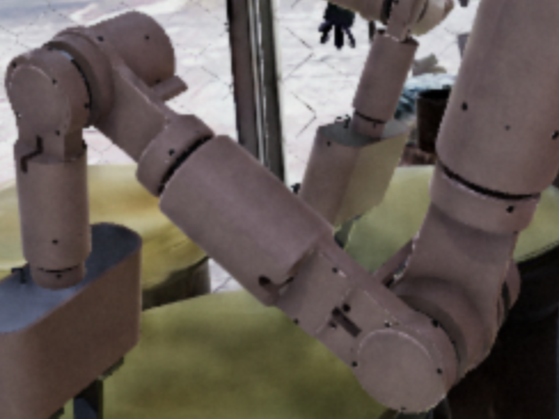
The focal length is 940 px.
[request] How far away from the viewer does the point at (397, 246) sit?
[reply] about 116.4 cm
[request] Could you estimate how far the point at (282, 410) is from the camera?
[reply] about 82.3 cm
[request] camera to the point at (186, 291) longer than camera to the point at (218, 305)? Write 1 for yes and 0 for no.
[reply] 1
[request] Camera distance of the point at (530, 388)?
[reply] about 119.2 cm
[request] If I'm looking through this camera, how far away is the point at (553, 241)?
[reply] about 114.8 cm
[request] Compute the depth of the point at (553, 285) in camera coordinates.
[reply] about 113.1 cm
